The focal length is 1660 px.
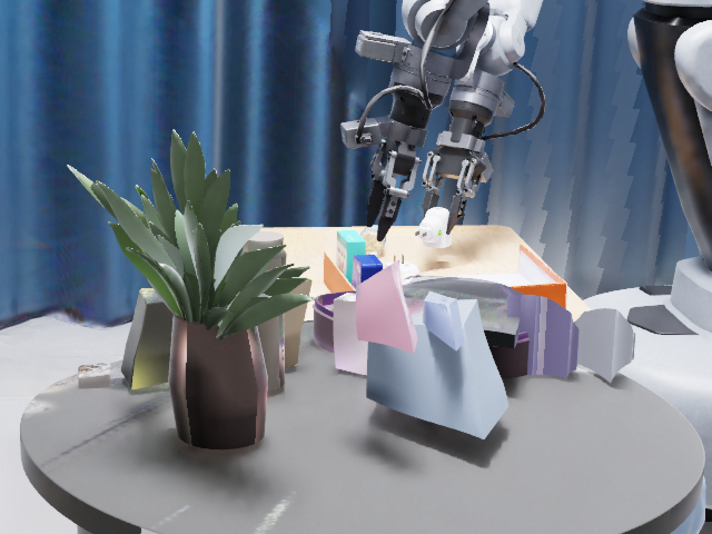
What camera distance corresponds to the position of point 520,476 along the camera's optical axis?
162.2 cm

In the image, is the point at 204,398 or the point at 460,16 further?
the point at 460,16

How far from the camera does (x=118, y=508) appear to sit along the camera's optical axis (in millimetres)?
1516

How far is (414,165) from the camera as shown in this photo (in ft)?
6.80

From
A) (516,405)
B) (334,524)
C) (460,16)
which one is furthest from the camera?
(460,16)

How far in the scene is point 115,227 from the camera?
1.65 metres

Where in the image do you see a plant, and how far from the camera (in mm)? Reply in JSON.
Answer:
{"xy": [201, 248], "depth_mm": 1577}

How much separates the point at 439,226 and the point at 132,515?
43.55 inches

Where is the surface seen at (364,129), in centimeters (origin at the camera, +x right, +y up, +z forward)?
(1.0, 17.1, 207.0)

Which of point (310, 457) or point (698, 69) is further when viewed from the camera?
point (698, 69)

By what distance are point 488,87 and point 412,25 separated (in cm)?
50.6

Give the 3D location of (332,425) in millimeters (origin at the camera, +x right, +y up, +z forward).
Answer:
(-25, -166, 1734)

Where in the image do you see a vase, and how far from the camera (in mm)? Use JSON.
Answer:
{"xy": [230, 396], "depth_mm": 1631}

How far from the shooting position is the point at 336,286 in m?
2.37

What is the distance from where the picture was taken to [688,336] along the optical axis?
2532 millimetres

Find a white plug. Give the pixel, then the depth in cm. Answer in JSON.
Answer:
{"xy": [426, 229], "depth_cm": 250.5}

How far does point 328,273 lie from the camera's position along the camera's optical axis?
7.941 ft

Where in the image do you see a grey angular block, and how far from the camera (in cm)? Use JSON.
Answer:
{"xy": [602, 329], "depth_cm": 189.8}

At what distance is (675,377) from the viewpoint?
7.915 ft

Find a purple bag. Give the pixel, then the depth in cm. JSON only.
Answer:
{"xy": [553, 326], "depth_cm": 189.1}

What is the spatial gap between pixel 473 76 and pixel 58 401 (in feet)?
3.26

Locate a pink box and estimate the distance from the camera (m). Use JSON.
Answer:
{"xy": [375, 315], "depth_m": 1.642}

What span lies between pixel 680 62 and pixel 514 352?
685 mm
